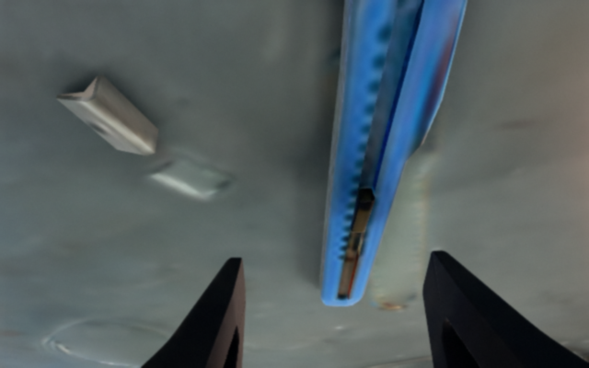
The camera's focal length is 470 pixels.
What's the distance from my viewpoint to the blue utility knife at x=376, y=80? roughly 76 millimeters
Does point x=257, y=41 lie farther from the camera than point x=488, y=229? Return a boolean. false
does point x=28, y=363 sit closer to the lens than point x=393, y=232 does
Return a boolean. false
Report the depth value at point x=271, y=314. roughly 190 millimeters
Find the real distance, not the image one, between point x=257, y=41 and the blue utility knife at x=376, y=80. roughly 22 millimeters
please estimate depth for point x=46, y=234 roughly 135 millimeters
